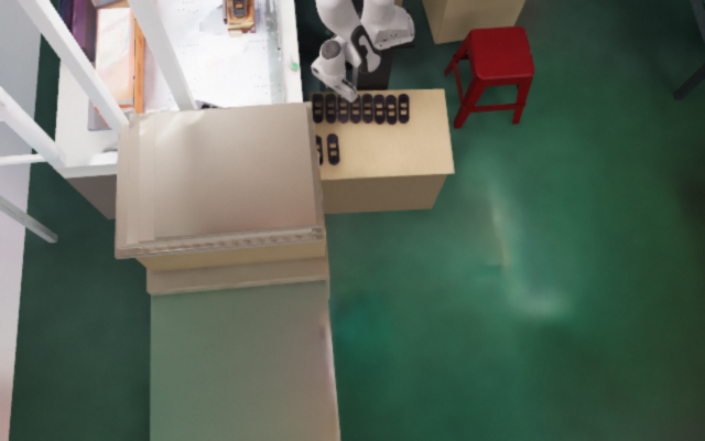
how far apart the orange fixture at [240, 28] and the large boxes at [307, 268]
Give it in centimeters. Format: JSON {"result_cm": 93}
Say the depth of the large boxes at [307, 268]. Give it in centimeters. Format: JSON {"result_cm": 194}
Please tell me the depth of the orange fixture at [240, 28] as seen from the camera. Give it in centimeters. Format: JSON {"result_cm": 217}
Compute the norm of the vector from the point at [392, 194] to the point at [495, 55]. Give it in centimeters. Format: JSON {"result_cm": 78}
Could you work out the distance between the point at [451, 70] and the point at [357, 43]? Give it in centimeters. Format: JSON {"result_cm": 120}
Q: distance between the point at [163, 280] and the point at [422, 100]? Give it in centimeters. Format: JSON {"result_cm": 129}
